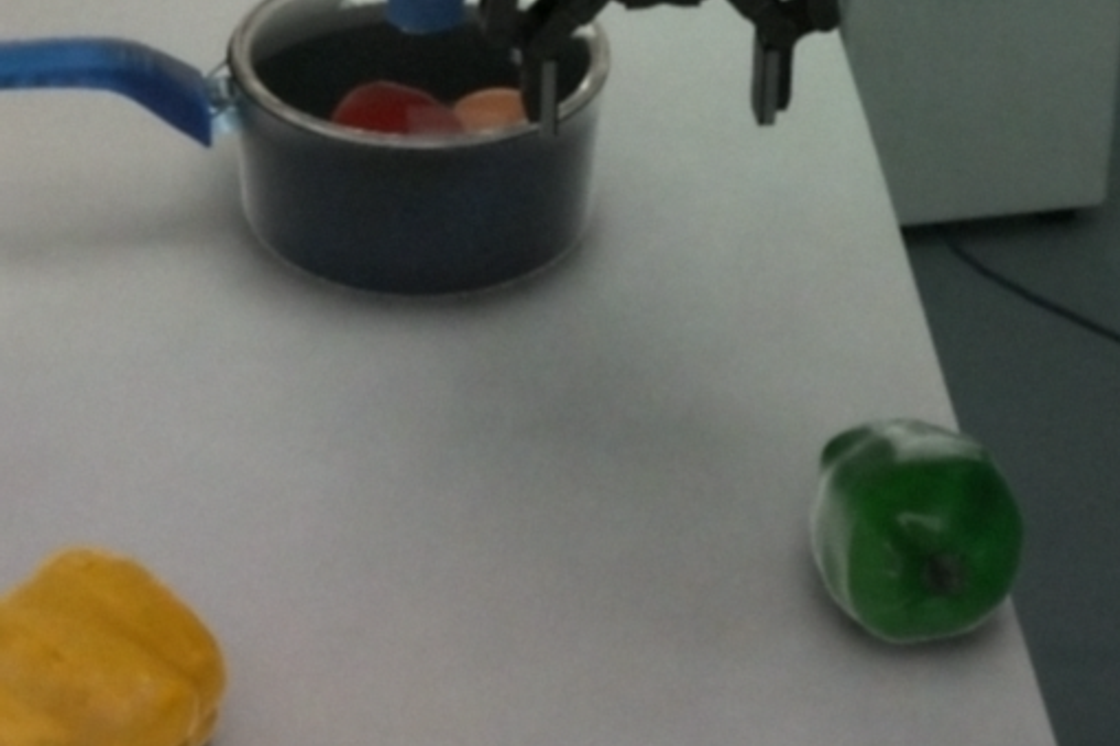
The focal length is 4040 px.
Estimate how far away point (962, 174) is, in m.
3.254
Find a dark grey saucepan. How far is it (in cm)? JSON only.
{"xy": [482, 243], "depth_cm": 179.3}
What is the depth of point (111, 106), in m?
1.944
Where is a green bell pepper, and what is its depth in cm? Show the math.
Position in the image: (905, 566)
Edge pixels: (905, 418), (930, 638)
Apparent size = sqrt((930 - 905)^2 + (638 - 418)^2) = 221 px
True size ≈ 9.1 cm
Depth = focal length * true size / apparent size = 4040 * 9.1 / 221 = 166.4 cm
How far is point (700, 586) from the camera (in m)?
1.627
